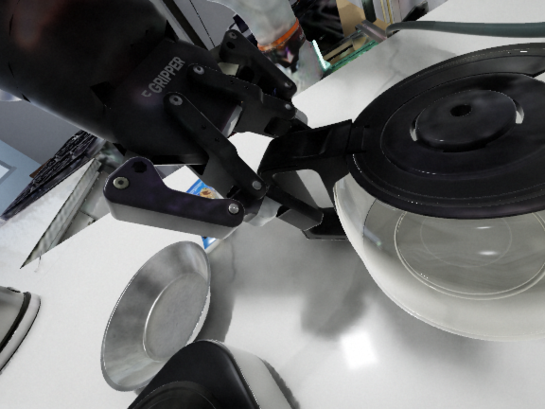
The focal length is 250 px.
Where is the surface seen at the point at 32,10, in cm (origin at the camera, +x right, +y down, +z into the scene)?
(-8.9, -7.2, 9.5)

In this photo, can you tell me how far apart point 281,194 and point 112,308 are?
0.31m

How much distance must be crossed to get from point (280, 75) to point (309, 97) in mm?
226

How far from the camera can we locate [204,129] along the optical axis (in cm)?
12.4

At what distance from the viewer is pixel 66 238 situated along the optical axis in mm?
782

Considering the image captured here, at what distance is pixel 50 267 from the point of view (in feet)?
1.72

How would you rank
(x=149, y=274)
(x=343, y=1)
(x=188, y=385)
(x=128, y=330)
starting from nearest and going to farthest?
(x=188, y=385) → (x=128, y=330) → (x=149, y=274) → (x=343, y=1)

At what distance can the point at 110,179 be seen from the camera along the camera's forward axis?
0.333 ft

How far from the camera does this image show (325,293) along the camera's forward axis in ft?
0.61

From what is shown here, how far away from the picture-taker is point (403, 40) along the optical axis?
335 mm

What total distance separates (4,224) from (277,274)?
155.3 cm

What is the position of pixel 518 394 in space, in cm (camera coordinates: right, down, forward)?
(11.2, 8.6, 11.2)

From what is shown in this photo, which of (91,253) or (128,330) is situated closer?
(128,330)

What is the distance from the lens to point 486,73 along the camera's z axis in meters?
0.11

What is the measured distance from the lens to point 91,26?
0.10 m

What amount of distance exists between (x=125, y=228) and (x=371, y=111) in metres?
0.45

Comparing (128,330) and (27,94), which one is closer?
(27,94)
